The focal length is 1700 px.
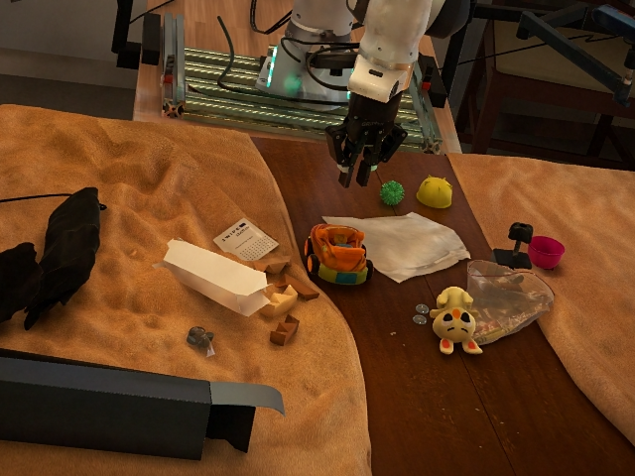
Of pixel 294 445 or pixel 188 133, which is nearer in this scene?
pixel 294 445

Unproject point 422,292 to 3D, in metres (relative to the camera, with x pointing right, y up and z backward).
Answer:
(0.157, -0.081, -2.561)

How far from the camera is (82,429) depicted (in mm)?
2034

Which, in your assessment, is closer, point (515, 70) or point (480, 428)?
point (480, 428)

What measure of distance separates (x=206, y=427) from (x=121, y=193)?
1.898ft

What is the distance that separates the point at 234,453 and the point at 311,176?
0.821m

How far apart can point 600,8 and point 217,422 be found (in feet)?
4.061

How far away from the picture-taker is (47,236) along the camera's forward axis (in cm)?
240.5

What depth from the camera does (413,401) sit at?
229.5 cm

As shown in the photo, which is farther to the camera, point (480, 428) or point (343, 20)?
point (343, 20)

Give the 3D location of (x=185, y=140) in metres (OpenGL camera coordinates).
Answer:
(-0.220, 0.162, -2.828)

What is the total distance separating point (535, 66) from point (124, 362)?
92.35 inches

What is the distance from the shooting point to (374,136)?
2.572 meters

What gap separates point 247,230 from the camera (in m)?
2.550

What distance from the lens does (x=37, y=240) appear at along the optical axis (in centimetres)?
245.5

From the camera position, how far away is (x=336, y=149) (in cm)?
254.8

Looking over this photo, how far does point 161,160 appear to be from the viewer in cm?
268.0
